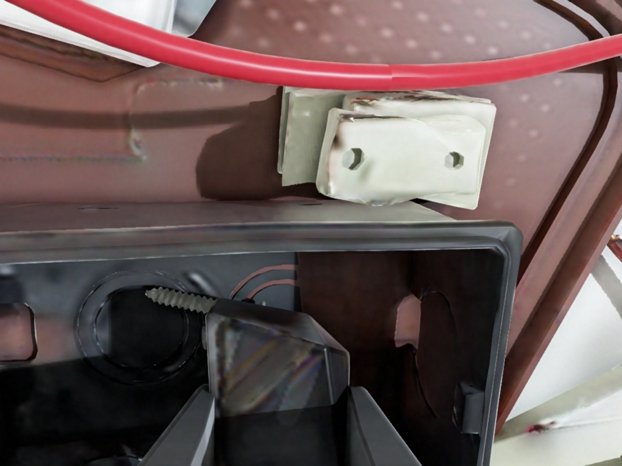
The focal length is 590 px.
Measured point to point, the small cream block at 367,125 and the point at 298,436 are 53 mm apart.
Looking through the camera, the point at 386,401 is about 142 mm away.
Between the point at 556,225 and the small cream block at 367,125, the greater distance from the camera belongs to the point at 556,225.
In the depth comparison of the point at 360,374 and the point at 298,436, the closer one is the point at 298,436.
distance from the point at 360,374 to the screw at 167,294 is roughly 49 mm
Given the screw at 167,294 and the point at 567,384, the farther one from the lens is the point at 567,384.
The point at 1,333 sits 126 mm from the camera.
